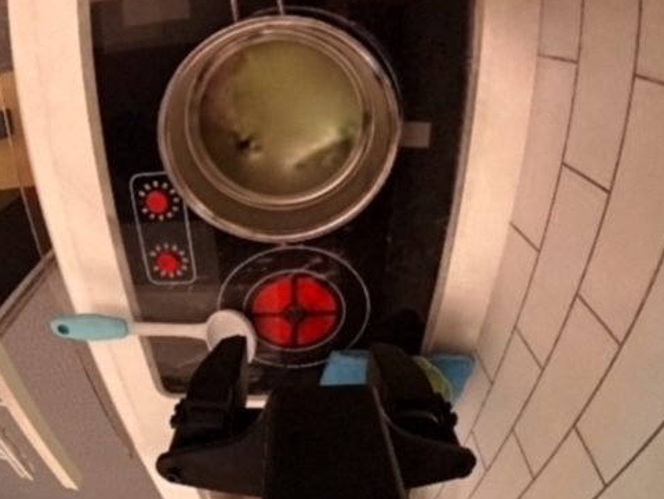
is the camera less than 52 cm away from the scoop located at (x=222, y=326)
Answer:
yes
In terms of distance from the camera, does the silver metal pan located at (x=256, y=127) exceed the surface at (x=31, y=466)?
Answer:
no
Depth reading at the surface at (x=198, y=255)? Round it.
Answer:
about 22 cm
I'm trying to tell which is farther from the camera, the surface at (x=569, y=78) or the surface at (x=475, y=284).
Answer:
the surface at (x=475, y=284)
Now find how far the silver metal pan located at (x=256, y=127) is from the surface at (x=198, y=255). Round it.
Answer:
about 8 cm
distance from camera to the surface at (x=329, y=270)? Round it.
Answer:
about 23 cm
